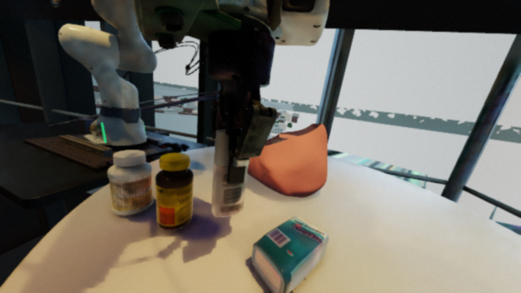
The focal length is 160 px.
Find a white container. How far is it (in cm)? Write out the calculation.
Location: (224, 194)
Endpoints: (212, 189), (244, 192)
Size in the image = sqrt((244 - 212)^2 + (192 - 189)^2) = 32 px
Actual size ≈ 4.5 cm
Depth = focal length * actual size / size in the image = 160 * 4.5 / 32 = 22.5 cm
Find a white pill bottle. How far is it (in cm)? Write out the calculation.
Location: (133, 180)
Endpoints: (129, 166), (133, 213)
Size in the image = sqrt((133 - 129)^2 + (213 - 166)^2) = 47 px
Actual size ≈ 7.6 cm
Depth = focal length * actual size / size in the image = 160 * 7.6 / 47 = 25.9 cm
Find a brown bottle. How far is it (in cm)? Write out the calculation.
Location: (181, 209)
Endpoints: (174, 170), (174, 229)
Size in the image = 229 - 170 = 59 px
Actual size ≈ 8.8 cm
Depth = focal length * actual size / size in the image = 160 * 8.8 / 59 = 23.9 cm
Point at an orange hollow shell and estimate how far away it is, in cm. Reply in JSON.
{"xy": [294, 165], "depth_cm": 33.1}
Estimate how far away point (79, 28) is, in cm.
47.7
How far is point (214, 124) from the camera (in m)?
0.235
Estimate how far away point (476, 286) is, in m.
0.213
